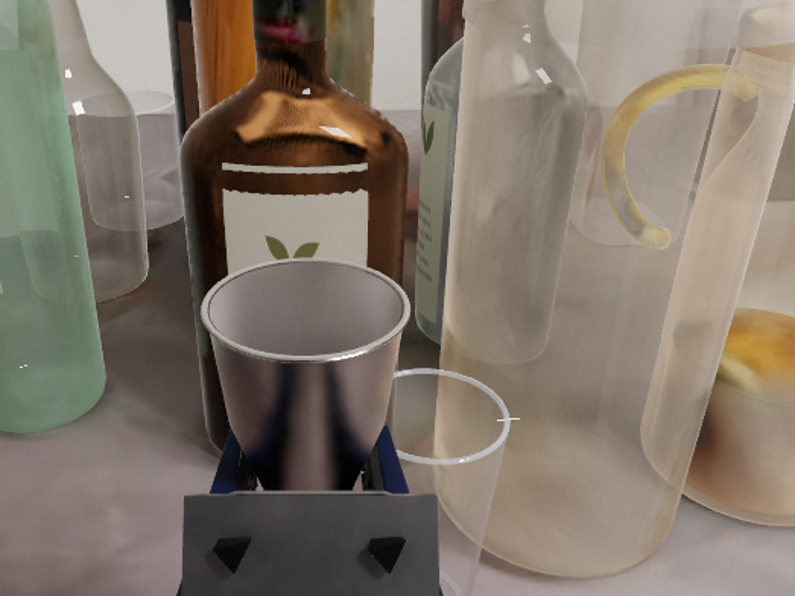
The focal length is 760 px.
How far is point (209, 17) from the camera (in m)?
0.37
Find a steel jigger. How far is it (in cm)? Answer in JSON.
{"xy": [300, 426], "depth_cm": 14.6}
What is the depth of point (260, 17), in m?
0.28
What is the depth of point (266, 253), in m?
0.31
